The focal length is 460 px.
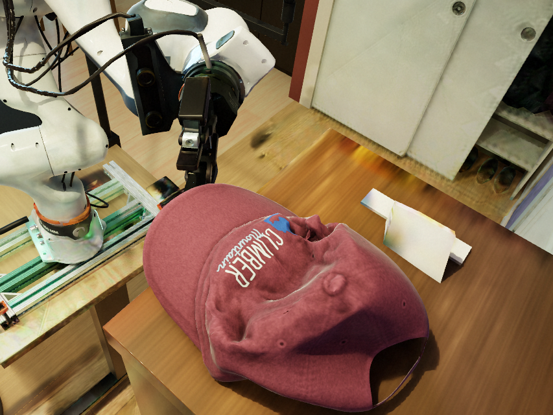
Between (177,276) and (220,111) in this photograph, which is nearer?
(177,276)

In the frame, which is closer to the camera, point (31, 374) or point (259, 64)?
point (259, 64)

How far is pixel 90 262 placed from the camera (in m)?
1.227

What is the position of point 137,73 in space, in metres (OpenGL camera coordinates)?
(-0.167, 0.161, -0.557)

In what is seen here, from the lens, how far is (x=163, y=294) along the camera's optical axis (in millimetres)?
415

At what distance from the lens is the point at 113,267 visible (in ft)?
4.166

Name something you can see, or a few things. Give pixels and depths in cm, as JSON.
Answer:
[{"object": "small white card", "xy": [436, 238], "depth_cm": 46.1}, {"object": "white rectangular slab", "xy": [373, 199], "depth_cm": 52.6}, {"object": "maroon hat", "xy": [231, 275], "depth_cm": 38.5}]

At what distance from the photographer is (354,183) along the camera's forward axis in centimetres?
54.4

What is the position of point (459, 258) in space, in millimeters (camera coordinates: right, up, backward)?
(191, -53, -487)

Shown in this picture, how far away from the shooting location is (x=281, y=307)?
13.92 inches

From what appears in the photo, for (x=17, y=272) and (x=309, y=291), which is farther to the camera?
(x=17, y=272)

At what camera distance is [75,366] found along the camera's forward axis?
1.805 metres

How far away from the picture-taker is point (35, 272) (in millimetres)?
1188

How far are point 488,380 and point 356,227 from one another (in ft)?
0.612

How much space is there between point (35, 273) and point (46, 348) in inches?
31.83

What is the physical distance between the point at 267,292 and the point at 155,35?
1.016 ft

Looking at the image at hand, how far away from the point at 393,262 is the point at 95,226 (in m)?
0.998

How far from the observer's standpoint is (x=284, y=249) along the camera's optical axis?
40.7 cm
